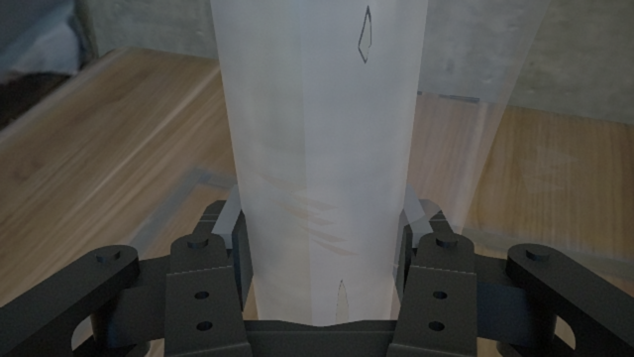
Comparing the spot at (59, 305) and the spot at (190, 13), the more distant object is the spot at (190, 13).
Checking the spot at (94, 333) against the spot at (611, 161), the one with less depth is the spot at (94, 333).
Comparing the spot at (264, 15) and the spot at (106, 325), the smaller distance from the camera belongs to the spot at (264, 15).
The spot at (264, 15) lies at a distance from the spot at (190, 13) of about 65 centimetres.
